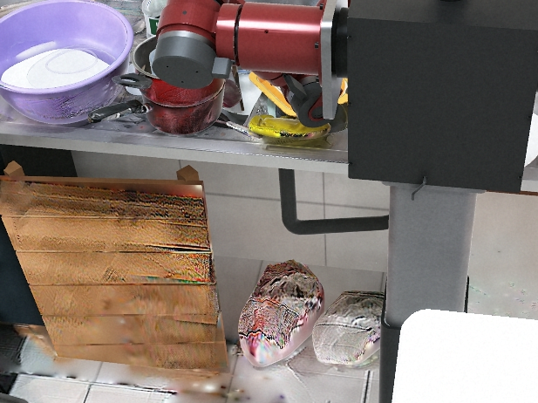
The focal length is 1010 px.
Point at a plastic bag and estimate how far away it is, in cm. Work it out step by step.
Location: (275, 297)
Opposite edges: (253, 365), (307, 266)
Size in pixels = √((307 − 253)² + (365 − 266)²) = 113 px
Physical size ≈ 31.2 cm
Distance = focal length × physical size / size in pixels = 1010 × 31.2 / 113 = 278.9 cm
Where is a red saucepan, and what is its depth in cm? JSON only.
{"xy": [197, 116], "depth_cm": 211.3}
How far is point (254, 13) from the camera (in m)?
1.57
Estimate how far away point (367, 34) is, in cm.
146.9
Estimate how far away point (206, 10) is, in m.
1.59
